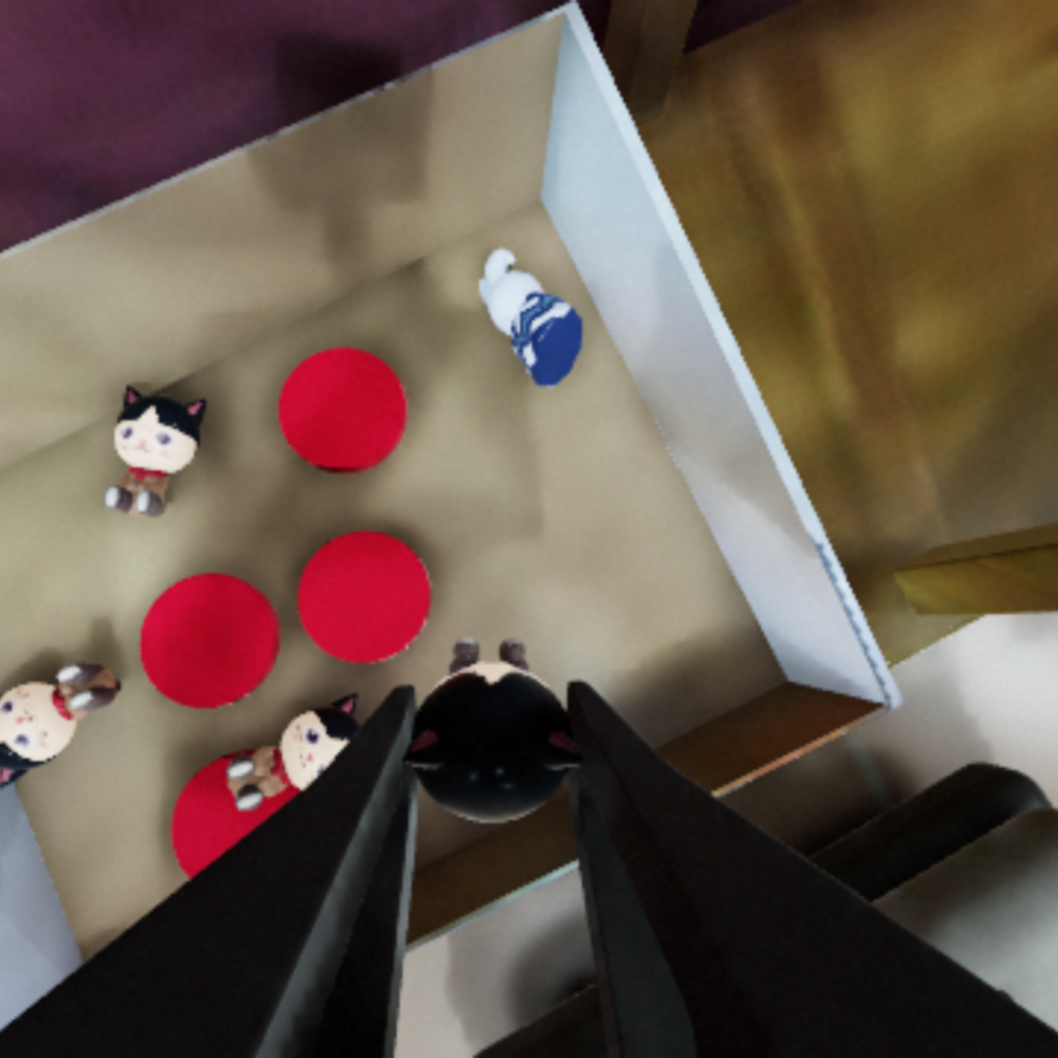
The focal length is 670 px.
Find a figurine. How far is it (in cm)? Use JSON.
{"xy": [10, 736], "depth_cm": 20.3}
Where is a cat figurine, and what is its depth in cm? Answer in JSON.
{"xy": [480, 774], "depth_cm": 9.5}
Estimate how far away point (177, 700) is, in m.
0.22
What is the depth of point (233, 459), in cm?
24.1
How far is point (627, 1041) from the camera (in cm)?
8.1
